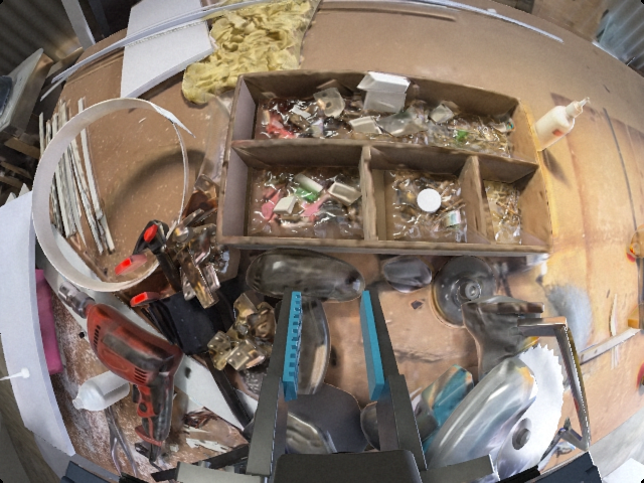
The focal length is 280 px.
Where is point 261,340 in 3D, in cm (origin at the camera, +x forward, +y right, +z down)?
(30.6, -7.2, 11.7)

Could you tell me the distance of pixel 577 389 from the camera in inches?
5.65

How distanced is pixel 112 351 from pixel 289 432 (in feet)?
0.838

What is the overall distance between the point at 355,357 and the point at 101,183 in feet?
1.626

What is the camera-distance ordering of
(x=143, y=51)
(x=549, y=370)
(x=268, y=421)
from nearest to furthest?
(x=268, y=421)
(x=549, y=370)
(x=143, y=51)

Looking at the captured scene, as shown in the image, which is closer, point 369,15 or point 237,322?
point 237,322

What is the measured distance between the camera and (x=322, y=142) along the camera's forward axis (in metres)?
0.274

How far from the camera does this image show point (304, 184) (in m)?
0.322

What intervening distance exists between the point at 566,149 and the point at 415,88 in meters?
0.326

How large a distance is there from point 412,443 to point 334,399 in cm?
20.0

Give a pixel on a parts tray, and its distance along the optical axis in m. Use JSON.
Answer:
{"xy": [515, 122], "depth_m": 0.290}

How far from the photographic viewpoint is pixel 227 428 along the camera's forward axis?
317mm

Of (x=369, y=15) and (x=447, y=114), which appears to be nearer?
(x=447, y=114)

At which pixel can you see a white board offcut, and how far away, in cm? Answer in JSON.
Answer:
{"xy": [140, 77], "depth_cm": 35.3}

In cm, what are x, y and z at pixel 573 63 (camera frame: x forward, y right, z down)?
(35.9, 59.9, -42.4)

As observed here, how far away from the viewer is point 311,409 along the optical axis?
214 millimetres

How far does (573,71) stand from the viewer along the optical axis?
1.169 ft

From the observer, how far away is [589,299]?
31.0cm

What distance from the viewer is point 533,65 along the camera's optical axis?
0.359 metres
